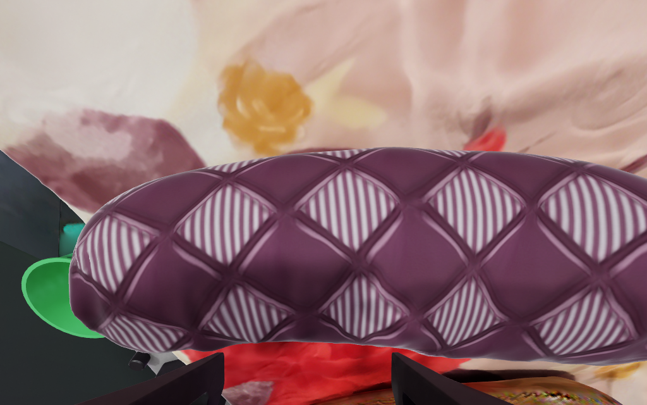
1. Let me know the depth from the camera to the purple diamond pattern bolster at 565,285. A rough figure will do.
The camera is 16 centimeters from the purple diamond pattern bolster at 565,285.
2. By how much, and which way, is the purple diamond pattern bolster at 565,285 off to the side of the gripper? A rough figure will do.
That's 16 centimeters right.
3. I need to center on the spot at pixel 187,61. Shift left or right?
Left, no doubt.
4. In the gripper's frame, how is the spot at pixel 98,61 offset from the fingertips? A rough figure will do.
Measured from the fingertips in the gripper's frame, the spot at pixel 98,61 lies 18 centimeters left, 18 centimeters up and 11 centimeters forward.
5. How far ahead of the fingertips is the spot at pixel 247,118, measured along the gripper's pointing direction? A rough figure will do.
Around 15 centimeters to go.
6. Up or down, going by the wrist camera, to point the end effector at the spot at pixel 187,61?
That's a move up.
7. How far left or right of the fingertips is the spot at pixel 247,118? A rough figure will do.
Roughly 7 centimeters left.
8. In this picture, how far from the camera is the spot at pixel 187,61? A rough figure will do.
22 centimeters from the camera.
